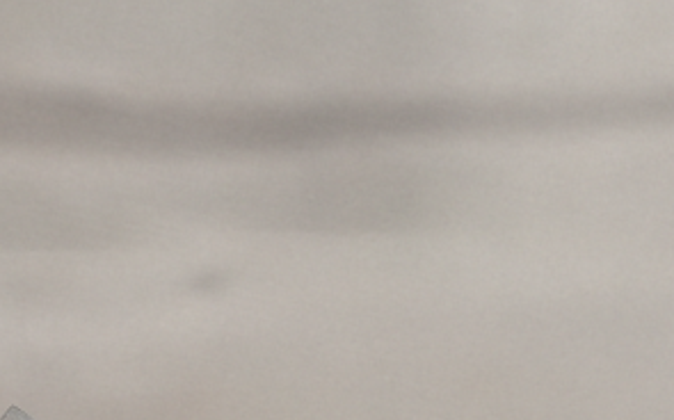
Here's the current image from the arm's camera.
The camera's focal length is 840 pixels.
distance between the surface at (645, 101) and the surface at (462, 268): 36 mm
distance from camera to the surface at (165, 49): 115 mm
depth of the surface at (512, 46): 116 mm
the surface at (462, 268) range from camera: 130 mm
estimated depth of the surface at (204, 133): 120 mm
